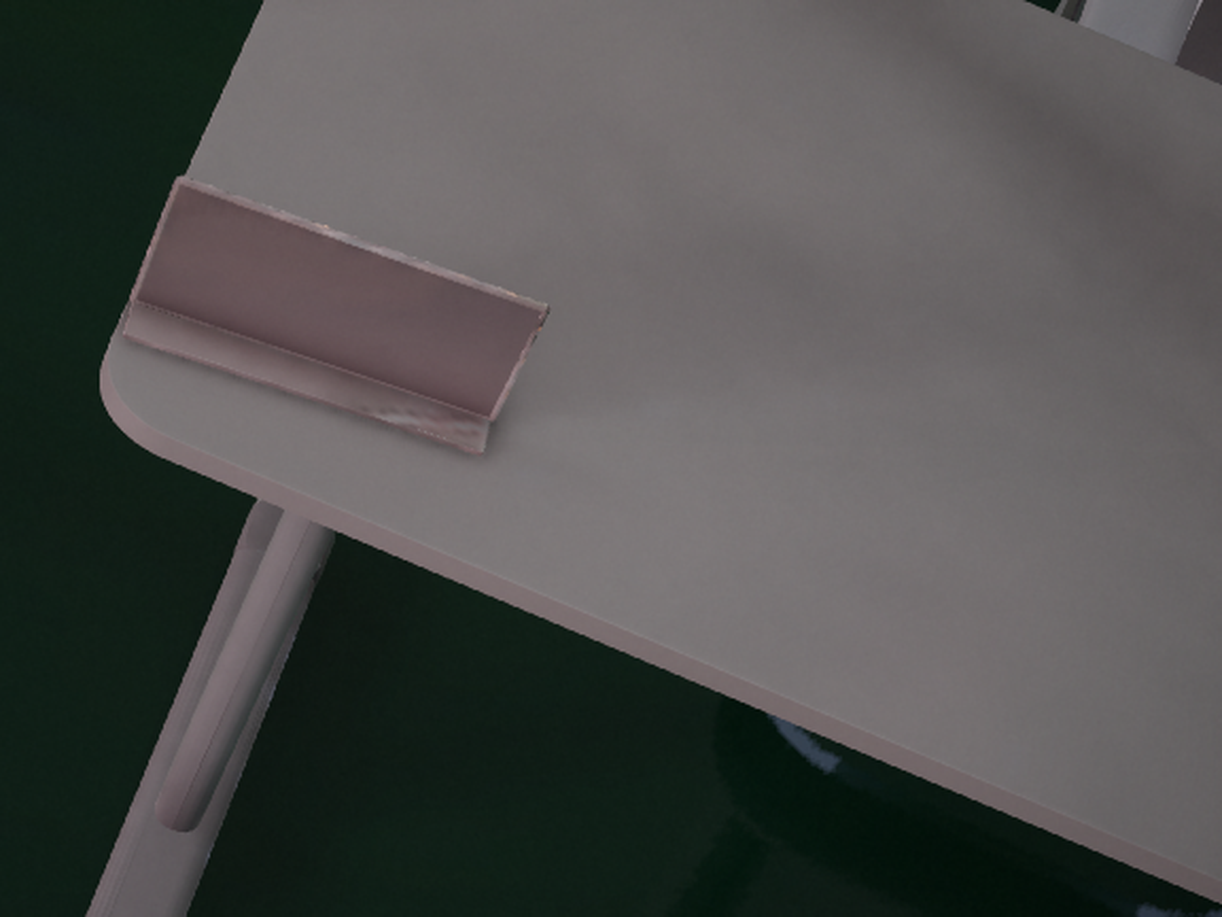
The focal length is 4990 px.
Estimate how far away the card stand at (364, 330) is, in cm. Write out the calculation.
Actual size ~ 20.5 cm
Endpoints: (146, 254), (513, 383)
Size in pixels = sqrt((513 - 146)**2 + (383 - 254)**2) = 389 px
Distance from the camera = focal length * actual size / size in pixels = 4990 * 20.5 / 389 = 263.0 cm
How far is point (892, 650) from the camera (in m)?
2.647
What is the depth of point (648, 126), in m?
2.840
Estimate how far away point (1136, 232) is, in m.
2.904
